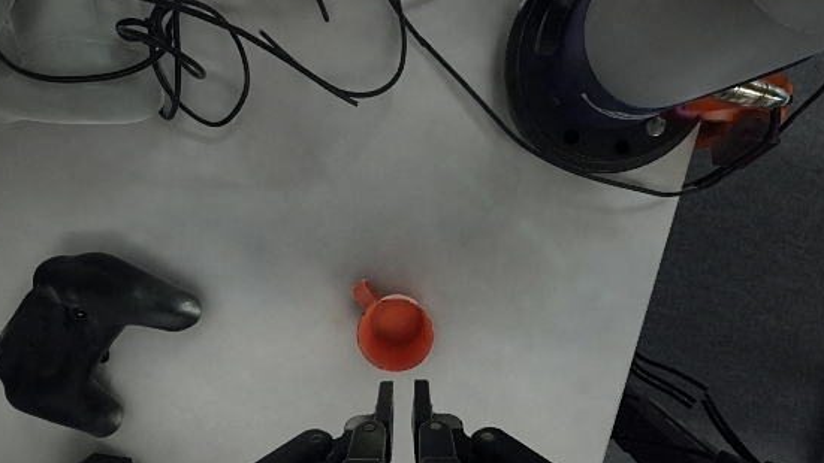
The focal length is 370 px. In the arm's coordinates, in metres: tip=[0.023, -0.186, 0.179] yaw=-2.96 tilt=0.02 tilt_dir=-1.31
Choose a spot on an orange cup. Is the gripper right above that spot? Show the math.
Orange cup: pixel (395, 321)
Going straight down, the gripper lands at: (407, 321)
Error right in the picture: about -0.010 m
Error up in the picture: about 0.000 m
Picture right, in the arm's axes = (cos(yaw), sin(yaw)) = (cos(-2.96), sin(-2.96)) = (-0.984, -0.181)
Picture up, in the arm's axes = (-sin(yaw), cos(yaw)) = (0.181, -0.984)
Move = error right * picture right + error up * picture up = -0.010 * (-0.984, -0.181) + 0.000 * (0.181, -0.984) = (0.010, 0.002) m
Goal = tip + move = (0.023, -0.186) + (0.010, 0.002) = (0.033, -0.184) m
Distance to move = sqrt(0.010^2 + 0.002^2) = 0.010 m
Lined up (within 0.02 m)? 0.010 < 0.02, so yes
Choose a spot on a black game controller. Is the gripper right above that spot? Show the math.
Black game controller: pixel (35, 366)
Going straight down, the gripper lands at: (407, 321)
Error right in the picture: about -0.277 m
Error up in the picture: about -0.021 m
Picture right, in the arm's axes = (cos(yaw), sin(yaw)) = (cos(-2.96), sin(-2.96)) = (-0.984, -0.181)
Picture up, in the arm's axes = (-sin(yaw), cos(yaw)) = (0.181, -0.984)
Move = error right * picture right + error up * picture up = -0.277 * (-0.984, -0.181) + (-0.021) * (0.181, -0.984) = (0.269, 0.071) m
Goal = tip + move = (0.023, -0.186) + (0.269, 0.071) = (0.292, -0.115) m
Distance to move = sqrt(0.269^2 + 0.071^2) = 0.278 m
Lined up (within 0.02 m)? 0.278 >= 0.02, so no
